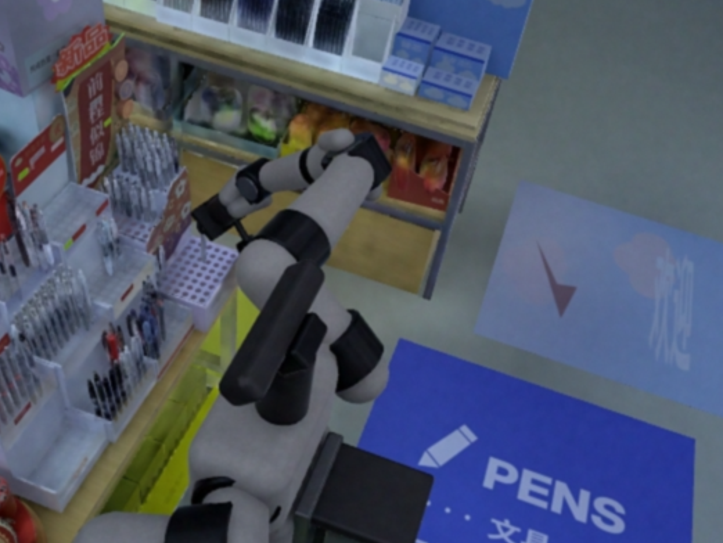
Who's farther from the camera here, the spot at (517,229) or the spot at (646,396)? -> spot at (517,229)
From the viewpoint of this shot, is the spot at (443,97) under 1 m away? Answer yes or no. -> No
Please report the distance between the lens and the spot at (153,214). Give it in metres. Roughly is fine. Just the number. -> 1.5
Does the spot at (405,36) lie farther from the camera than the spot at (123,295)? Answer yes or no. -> Yes
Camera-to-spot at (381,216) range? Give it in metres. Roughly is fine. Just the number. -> 2.6
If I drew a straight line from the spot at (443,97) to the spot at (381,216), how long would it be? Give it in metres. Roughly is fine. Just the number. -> 0.5
